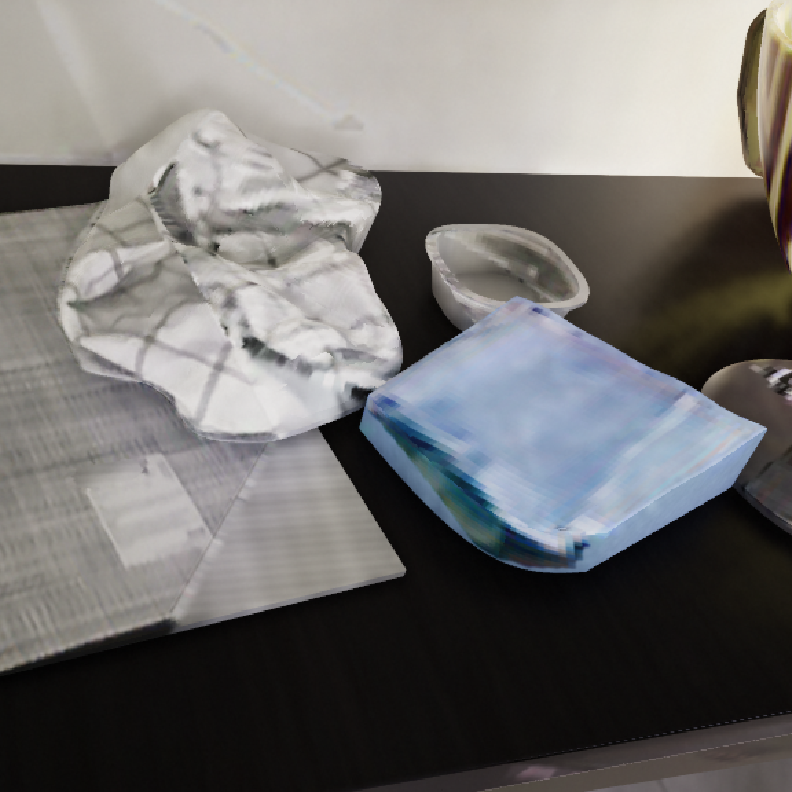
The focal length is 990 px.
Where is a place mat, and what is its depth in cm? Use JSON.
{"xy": [13, 437], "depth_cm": 47.1}
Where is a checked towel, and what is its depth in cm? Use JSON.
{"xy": [157, 292], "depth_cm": 52.0}
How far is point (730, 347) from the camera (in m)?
0.636
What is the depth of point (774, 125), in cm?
62.3
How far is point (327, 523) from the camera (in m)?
0.459
